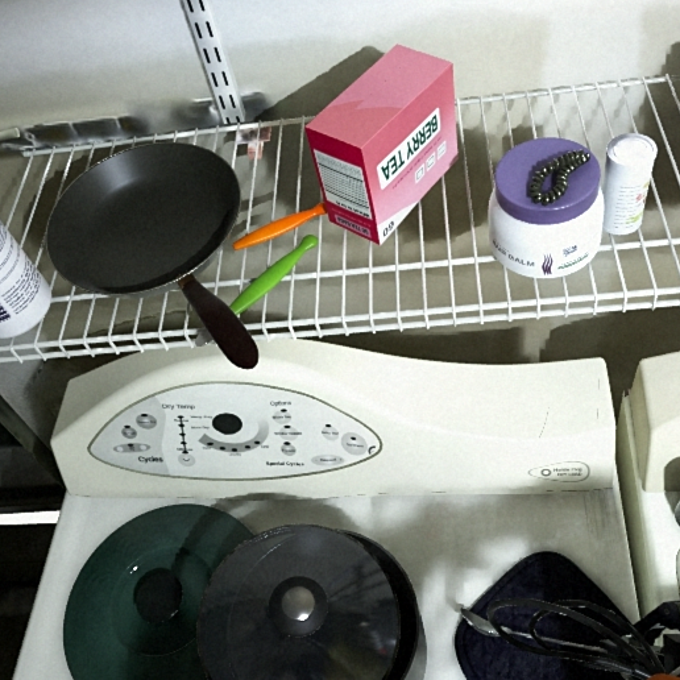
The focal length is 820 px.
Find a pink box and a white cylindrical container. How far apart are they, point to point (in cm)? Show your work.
Pink box: pixel (393, 102), depth: about 73.9 cm
White cylindrical container: pixel (637, 153), depth: about 70.2 cm
Difference across the image: about 21.3 cm
Depth difference = 73.9 - 70.2 = 3.7 cm
Straight-line distance = sqrt(difference across the image^2 + depth difference^2) = sqrt(21.3^2 + 3.7^2) = 21.6 cm
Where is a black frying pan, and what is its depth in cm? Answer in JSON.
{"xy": [137, 220], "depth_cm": 87.5}
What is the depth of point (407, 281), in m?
1.221
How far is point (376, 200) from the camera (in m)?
0.758
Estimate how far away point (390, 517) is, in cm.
96.0
